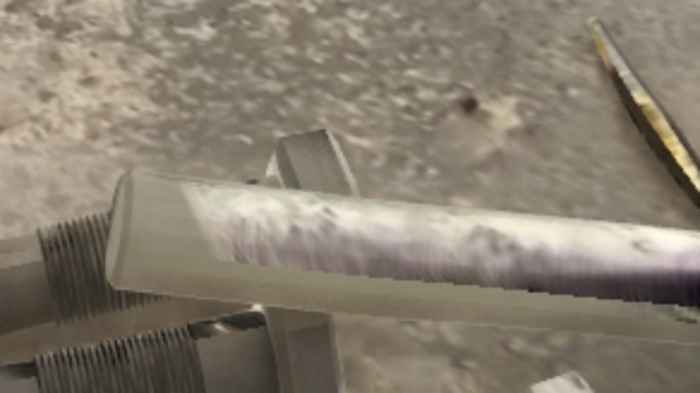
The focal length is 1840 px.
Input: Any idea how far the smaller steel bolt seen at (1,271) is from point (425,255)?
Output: 18.8 centimetres
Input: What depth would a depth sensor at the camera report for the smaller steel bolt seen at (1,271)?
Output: 78.5 centimetres
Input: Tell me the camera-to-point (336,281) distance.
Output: 72.4 centimetres
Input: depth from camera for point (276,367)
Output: 76.2 centimetres
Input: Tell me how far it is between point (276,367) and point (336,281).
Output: 5.9 centimetres
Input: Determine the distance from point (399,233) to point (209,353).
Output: 9.6 centimetres
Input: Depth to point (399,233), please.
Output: 73.1 centimetres
